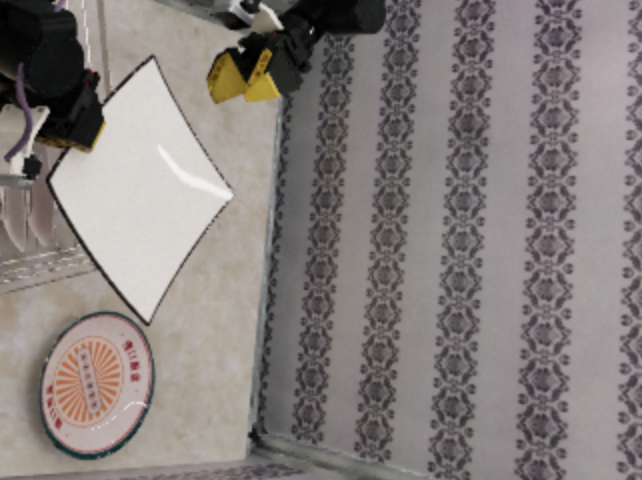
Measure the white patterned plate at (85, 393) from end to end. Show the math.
Physical span ≈ 20.0 cm
Endpoints: (62, 451), (129, 318)
Span in pixels = √((129 - 62)² + (451 - 318)²) = 149 px
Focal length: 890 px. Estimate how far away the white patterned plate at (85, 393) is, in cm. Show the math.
Depth = focal length × physical span / span in pixels = 890 × 20.0 / 149 = 119.5 cm
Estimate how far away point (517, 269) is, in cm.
125.2
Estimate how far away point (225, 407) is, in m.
1.44
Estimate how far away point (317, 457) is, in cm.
140.4
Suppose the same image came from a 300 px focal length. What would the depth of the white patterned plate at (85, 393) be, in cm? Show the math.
Depth = focal length × physical span / span in pixels = 300 × 20.0 / 149 = 40.3 cm
